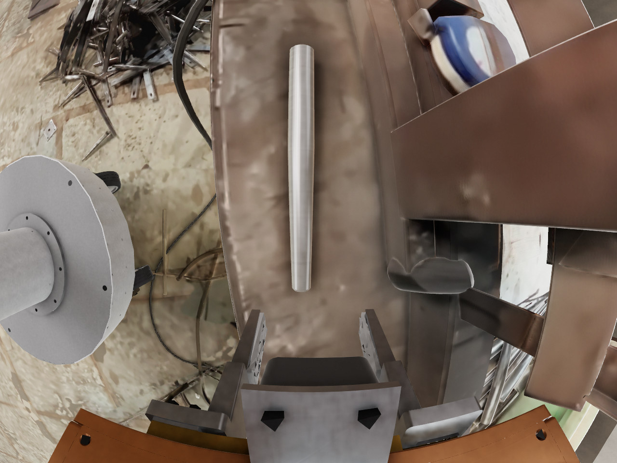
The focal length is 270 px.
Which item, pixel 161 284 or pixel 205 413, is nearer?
pixel 205 413

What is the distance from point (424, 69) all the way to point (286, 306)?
167mm

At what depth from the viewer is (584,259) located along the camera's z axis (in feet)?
0.181

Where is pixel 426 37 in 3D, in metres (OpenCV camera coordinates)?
(0.066, -0.108, 0.112)

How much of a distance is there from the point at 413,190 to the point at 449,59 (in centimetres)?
7.4

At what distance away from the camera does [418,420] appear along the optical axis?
0.201ft

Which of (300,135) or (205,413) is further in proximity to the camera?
(300,135)

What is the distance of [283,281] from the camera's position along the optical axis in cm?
16.1

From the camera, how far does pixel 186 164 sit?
0.794m

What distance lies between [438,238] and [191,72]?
3.174 feet

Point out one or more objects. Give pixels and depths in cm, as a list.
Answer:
- black grinder power cord (194, 118): 26.1 cm
- silver metal rod (301, 160): 14.2 cm

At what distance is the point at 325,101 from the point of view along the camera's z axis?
15.8cm

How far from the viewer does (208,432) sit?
0.061 m

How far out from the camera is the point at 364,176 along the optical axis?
0.169m

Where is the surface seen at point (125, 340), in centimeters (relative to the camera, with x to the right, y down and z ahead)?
(-67.9, 40.3, 77.6)

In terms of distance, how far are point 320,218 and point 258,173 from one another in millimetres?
46

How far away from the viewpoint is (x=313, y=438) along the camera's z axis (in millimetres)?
38

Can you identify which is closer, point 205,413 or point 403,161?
point 205,413
